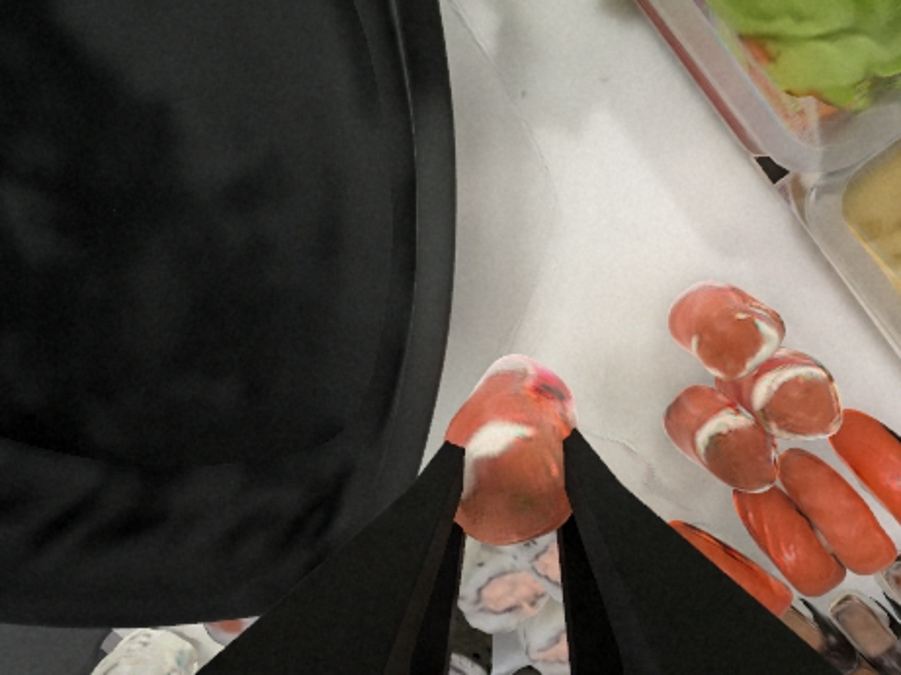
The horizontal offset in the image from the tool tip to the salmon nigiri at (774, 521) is 11.5 cm to the right.
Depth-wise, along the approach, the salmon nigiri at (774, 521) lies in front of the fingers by 4.3 cm.
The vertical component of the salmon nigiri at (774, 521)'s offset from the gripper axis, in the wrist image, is 8.6 cm down.
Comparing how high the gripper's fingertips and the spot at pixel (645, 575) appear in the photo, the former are higher.
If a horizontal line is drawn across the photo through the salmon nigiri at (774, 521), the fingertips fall above it.
